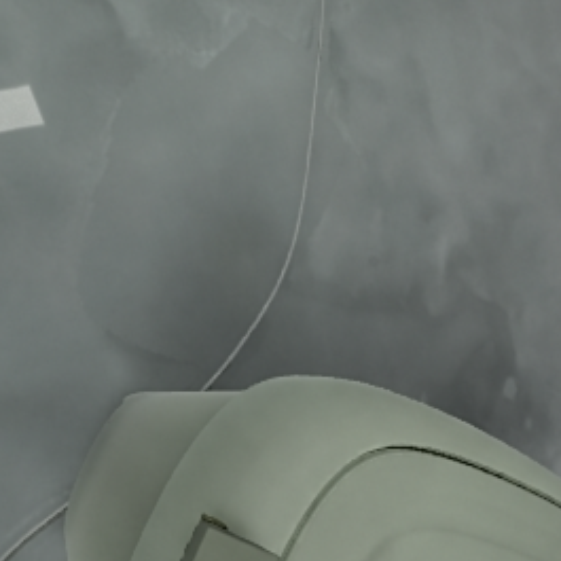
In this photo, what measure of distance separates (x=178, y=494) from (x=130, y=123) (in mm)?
489

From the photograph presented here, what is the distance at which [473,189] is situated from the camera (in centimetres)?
83.4

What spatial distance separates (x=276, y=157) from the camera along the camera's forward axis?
0.677 metres

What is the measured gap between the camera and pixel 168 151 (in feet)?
2.000

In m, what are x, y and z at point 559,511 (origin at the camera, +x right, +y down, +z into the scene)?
(0.125, 0.108, 0.233)

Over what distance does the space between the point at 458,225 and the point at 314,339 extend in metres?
0.301

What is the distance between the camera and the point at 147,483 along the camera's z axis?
0.258 meters

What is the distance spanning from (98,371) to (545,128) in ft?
2.638

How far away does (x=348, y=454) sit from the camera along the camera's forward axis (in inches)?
7.34

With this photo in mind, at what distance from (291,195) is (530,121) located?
1.532 ft

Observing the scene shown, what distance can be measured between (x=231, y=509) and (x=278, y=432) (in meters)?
0.033

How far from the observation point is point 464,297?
2.611 ft

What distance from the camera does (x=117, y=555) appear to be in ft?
0.781

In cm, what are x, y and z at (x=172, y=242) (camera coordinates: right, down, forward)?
(-12.8, -3.5, 59.3)

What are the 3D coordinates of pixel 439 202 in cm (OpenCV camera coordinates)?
(22.0, -9.8, 79.8)

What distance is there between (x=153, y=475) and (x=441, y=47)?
78.0 centimetres

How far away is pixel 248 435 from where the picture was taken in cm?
19.3

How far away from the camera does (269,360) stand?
0.627 m
